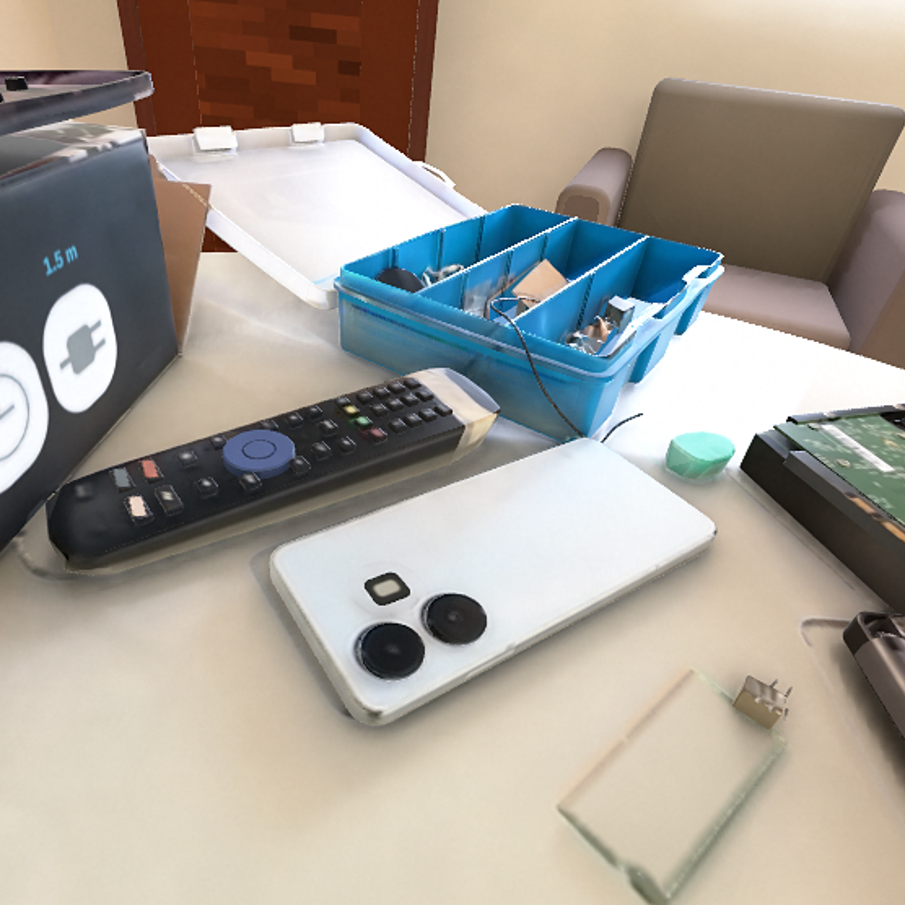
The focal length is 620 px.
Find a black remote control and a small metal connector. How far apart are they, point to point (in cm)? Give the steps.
Black remote control: pixel (140, 503), depth: about 21.2 cm
Small metal connector: pixel (759, 699), depth: about 18.5 cm
Offset across the image: about 20.4 cm
Depth offset = 21.2 - 18.5 = 2.7 cm
Total distance = sqrt(offset across the image^2 + depth offset^2) = sqrt(20.4^2 + 2.7^2) = 20.6 cm
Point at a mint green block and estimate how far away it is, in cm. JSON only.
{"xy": [702, 459], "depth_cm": 27.9}
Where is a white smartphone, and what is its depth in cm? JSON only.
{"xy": [498, 568], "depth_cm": 21.9}
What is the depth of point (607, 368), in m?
0.281
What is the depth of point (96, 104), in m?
0.170
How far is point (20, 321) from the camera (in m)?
0.212
